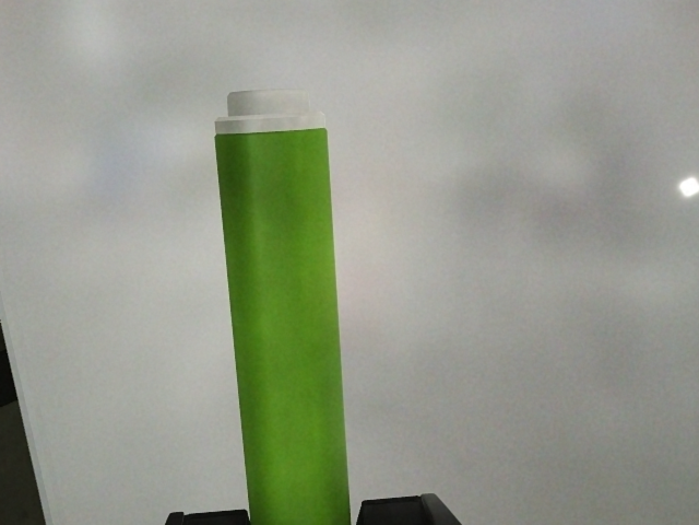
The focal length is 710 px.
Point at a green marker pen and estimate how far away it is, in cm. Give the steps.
Position in the image: (270, 269)
Edge pixels: (230, 311), (337, 305)
Size in the image = √((337 − 230)² + (311 − 305)²) = 107 px
Physical size ≈ 1.4 cm
Depth = focal length × physical size ÷ size in the image = 710 × 1.4 ÷ 107 = 9.3 cm
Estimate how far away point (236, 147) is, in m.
0.09
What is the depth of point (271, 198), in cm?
8.9
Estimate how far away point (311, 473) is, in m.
0.10
